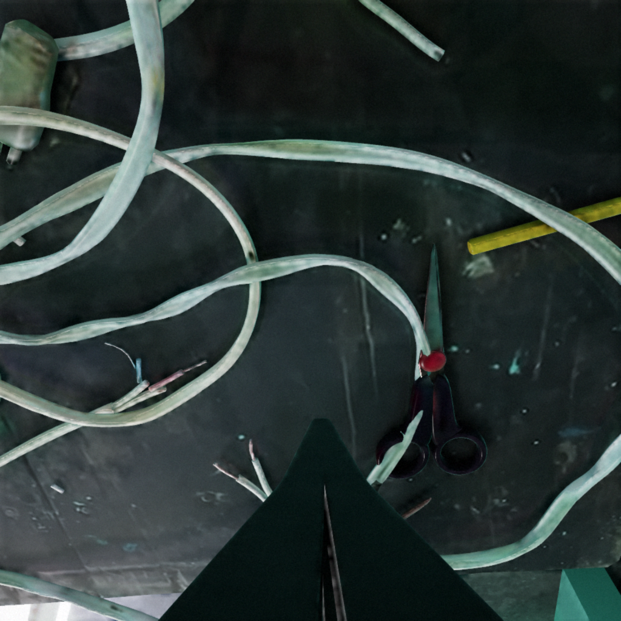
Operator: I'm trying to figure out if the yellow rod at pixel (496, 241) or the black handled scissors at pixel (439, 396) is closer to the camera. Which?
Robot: yellow rod
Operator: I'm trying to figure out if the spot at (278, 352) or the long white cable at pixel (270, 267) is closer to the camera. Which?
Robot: long white cable at pixel (270, 267)
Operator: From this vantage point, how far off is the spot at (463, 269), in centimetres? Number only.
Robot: 19.3
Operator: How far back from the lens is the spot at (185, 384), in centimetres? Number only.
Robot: 22.3
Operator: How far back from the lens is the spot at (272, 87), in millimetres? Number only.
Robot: 160
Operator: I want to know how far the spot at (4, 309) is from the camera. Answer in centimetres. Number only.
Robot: 20.3
